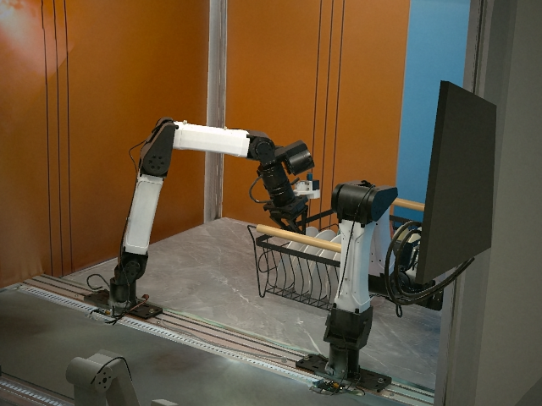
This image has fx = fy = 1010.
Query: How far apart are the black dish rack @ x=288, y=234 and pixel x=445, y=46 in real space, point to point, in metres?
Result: Roughly 0.72 m
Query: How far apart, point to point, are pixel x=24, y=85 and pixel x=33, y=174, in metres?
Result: Roughly 0.23 m
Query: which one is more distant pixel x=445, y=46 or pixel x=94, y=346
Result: Pixel x=445, y=46
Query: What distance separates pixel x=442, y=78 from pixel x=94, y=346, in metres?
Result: Roughly 1.19 m
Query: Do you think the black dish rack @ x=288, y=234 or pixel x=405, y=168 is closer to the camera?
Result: The black dish rack @ x=288, y=234
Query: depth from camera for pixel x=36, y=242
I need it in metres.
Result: Roughly 2.61 m
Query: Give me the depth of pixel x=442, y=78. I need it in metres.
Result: Roughly 2.73 m
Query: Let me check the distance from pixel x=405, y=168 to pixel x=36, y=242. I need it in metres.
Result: Roughly 1.03 m
